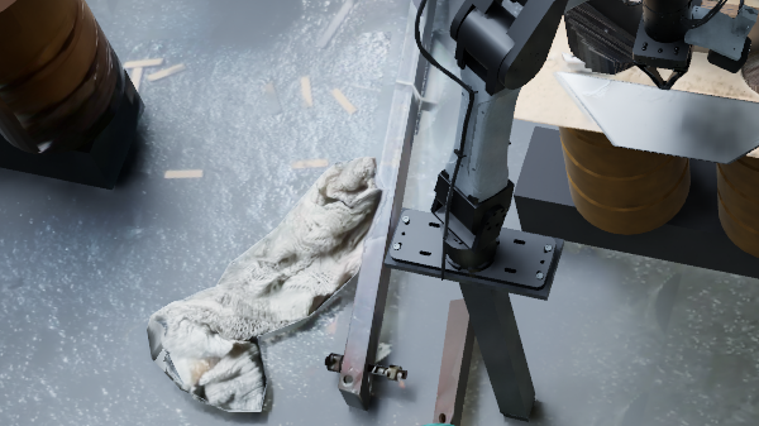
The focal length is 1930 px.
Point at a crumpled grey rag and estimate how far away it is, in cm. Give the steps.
Pixel: (297, 262)
Edge pixels: (177, 386), (380, 218)
Apparent span = √((380 - 177)² + (386 - 218)²) = 264 px
Real span ≈ 39.9 cm
Distance = focal length · real span / apparent span = 1930 · 39.9 / 264 = 291.7 cm
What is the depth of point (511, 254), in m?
2.371
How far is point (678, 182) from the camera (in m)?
2.734
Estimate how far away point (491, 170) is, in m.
2.220
